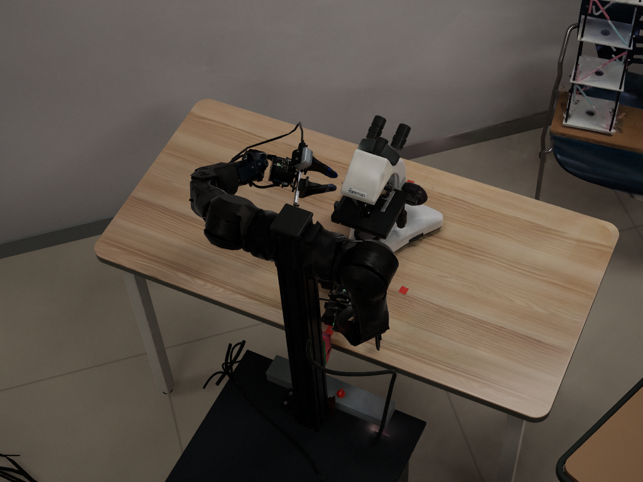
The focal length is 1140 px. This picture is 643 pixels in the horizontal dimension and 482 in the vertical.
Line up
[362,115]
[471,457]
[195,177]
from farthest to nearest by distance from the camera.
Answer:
1. [362,115]
2. [471,457]
3. [195,177]

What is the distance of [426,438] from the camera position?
3.323 meters

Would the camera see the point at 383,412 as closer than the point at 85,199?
Yes

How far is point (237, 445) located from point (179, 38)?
1.214m

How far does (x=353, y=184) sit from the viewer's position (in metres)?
2.578

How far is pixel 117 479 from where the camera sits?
3285 millimetres

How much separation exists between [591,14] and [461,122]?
2.130ft

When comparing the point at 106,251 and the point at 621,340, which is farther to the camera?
the point at 621,340

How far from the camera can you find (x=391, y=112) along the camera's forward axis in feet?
12.428

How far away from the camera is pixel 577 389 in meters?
3.400

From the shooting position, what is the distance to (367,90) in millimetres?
3674

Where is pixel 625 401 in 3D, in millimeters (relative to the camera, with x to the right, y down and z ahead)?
(677, 359, 2546)

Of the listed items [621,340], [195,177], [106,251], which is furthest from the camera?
[621,340]

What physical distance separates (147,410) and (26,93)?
0.997 m

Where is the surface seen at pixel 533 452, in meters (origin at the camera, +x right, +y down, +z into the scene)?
(0.608, 0.606, 3.282)

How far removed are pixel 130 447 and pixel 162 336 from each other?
391 millimetres

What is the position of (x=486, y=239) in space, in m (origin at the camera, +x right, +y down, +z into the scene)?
(0.413, -0.004, 2.854)

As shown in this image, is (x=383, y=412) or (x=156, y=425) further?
(x=156, y=425)

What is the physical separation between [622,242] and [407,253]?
1.175m

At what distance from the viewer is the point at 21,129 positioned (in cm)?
339.7

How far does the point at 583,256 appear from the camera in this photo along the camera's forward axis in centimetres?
281.0

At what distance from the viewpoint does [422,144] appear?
155.11 inches

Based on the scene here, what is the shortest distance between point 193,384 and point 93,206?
0.707 m
